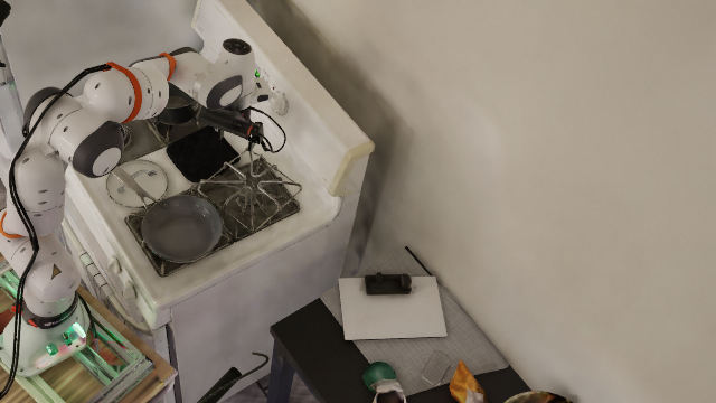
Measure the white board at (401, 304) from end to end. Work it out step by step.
Actual size ≈ 29.6 cm
Opposite edges: (341, 307), (440, 303)
Apparent size = √((440 − 341)² + (307 − 303)²) = 99 px
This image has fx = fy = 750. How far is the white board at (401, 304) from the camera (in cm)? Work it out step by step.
Depth = focal length × actual size / apparent size = 750 × 29.6 / 99 = 224.2 cm
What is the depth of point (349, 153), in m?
1.940
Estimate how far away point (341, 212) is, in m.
2.147
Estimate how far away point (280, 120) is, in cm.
211.8
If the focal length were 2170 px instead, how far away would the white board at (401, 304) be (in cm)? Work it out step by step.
Depth = focal length × actual size / apparent size = 2170 × 29.6 / 99 = 648.8 cm
